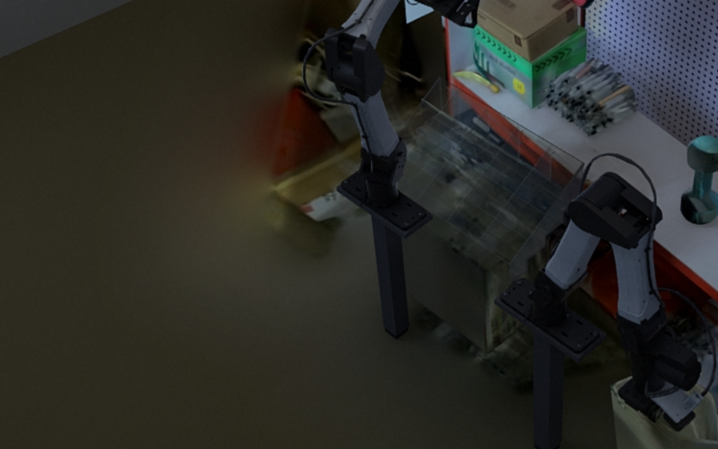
**Question:** Quick one: the surface at [366, 33] nearer the lens than the brown cardboard box at [538, 24]? Return JSON.
**Answer:** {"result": true}

**Question:** Checking: how far is the surface at [491, 22] from the brown cardboard box at [538, 24]? [m] Return JSON.
**Answer:** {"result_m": 0.11}

**Question:** Is the surface at [363, 133] located more distant from the camera compared to the surface at [587, 215]? Return JSON.
**Answer:** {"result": true}

**Question:** Tell me the distance from the viewpoint to the surface at [553, 433]. [m] Return JSON.
**Answer:** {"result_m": 2.77}

